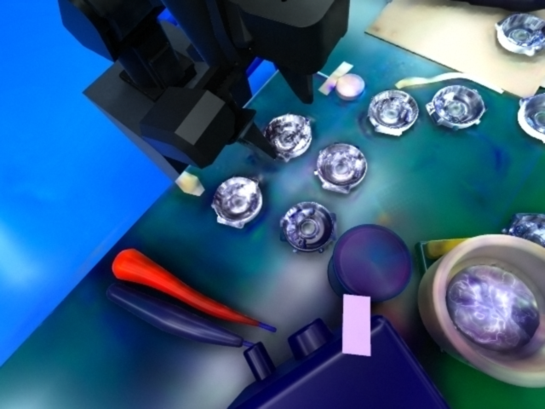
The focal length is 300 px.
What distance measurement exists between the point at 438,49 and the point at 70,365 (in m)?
0.463

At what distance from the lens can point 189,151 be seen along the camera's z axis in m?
0.178

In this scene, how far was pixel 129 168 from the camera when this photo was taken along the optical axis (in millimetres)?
1055

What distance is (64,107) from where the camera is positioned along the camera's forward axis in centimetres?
118.5

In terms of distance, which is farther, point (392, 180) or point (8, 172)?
point (8, 172)

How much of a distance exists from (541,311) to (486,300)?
33 mm

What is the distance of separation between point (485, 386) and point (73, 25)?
1.406 ft

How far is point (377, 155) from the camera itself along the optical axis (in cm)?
29.0

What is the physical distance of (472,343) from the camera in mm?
192

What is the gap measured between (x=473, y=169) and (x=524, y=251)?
0.109 metres

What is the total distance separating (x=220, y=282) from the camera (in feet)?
0.873

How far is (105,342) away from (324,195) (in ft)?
0.756

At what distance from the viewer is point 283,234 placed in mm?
263

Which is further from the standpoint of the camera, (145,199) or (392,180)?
(145,199)

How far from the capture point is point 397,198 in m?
0.274

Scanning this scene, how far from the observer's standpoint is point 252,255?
27.1 centimetres

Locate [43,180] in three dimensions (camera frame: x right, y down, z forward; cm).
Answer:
(-81.1, -8.6, 107.8)

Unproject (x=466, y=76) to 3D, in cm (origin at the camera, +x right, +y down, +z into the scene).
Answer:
(19.6, -12.9, 30.7)

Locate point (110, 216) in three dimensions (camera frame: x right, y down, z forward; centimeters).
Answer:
(-53.3, 4.1, 99.9)

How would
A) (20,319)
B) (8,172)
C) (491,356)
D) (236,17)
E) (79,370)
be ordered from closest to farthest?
1. (236,17)
2. (491,356)
3. (79,370)
4. (20,319)
5. (8,172)

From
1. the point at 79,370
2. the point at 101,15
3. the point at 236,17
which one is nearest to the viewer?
the point at 236,17

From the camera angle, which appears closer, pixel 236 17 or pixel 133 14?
pixel 236 17

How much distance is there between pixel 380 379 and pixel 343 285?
0.186 feet
